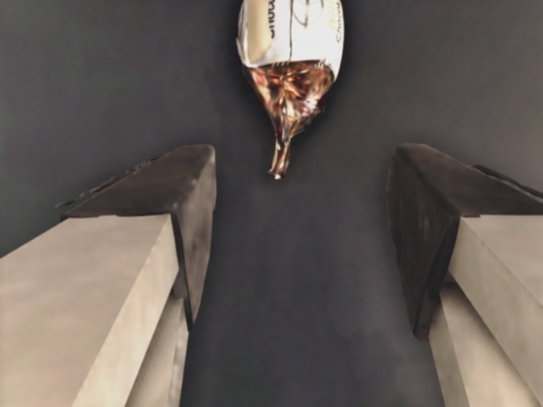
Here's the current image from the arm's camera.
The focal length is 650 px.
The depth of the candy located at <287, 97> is 13.0 cm.
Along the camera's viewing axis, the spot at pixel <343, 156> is 13.6 cm out.
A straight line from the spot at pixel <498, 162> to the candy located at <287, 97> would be 4.6 cm long.
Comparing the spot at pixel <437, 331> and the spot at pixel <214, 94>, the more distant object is the spot at pixel <214, 94>.
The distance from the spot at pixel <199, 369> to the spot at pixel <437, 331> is 5.7 cm.
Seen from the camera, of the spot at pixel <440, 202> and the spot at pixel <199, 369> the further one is the spot at pixel <199, 369>.
